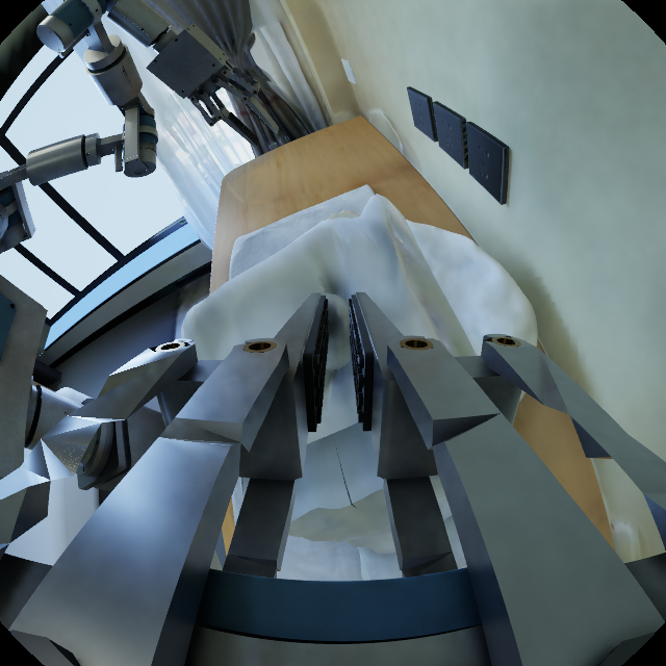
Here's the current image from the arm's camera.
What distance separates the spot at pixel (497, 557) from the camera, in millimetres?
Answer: 13 millimetres
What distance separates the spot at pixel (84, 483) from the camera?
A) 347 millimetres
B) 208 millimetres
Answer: A
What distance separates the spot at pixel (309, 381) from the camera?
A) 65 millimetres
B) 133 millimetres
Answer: A
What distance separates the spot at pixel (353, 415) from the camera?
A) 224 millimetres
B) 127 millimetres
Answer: B
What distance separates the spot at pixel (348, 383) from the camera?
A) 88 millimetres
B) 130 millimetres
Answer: B
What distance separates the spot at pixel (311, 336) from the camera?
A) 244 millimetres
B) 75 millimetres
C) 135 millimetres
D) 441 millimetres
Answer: B
